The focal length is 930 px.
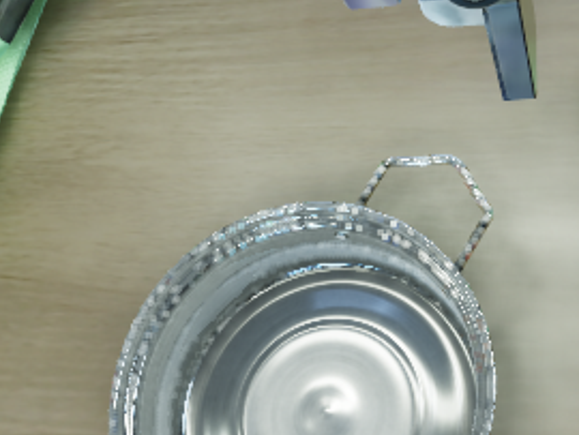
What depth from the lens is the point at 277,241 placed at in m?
0.258

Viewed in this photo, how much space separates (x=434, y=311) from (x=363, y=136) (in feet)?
0.207

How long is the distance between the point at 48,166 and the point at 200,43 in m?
0.067

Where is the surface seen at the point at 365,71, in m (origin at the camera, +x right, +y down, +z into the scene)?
(0.025, -0.047, 0.298)

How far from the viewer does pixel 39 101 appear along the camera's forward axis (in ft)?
1.115

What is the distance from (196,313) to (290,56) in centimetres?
9.6

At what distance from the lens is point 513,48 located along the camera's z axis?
18.5cm

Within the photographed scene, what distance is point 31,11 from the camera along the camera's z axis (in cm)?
35.4

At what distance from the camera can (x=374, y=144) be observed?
11.24 inches

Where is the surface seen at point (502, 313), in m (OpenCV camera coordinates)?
(0.058, 0.026, 0.250)

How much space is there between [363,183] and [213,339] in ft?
0.211

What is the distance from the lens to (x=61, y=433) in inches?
11.07

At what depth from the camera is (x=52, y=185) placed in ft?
1.056

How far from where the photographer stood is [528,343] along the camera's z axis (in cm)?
24.4
